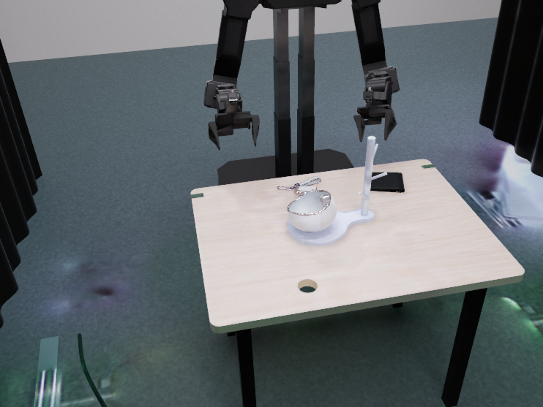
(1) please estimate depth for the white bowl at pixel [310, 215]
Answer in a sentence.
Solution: The camera's distance to the white bowl at pixel [310, 215] comes out to 4.8 feet.
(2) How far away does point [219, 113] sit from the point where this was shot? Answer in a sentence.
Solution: In camera coordinates, point [219, 113] has a depth of 5.2 feet.
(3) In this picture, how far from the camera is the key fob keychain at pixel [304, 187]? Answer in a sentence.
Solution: The key fob keychain at pixel [304, 187] is at a depth of 5.6 feet.
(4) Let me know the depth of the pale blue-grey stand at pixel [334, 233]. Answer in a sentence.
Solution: The camera's distance to the pale blue-grey stand at pixel [334, 233] comes out to 5.0 feet.
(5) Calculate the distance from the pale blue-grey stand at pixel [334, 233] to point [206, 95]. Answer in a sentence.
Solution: Point [206, 95] lies at a distance from the pale blue-grey stand at pixel [334, 233] of about 2.2 feet.
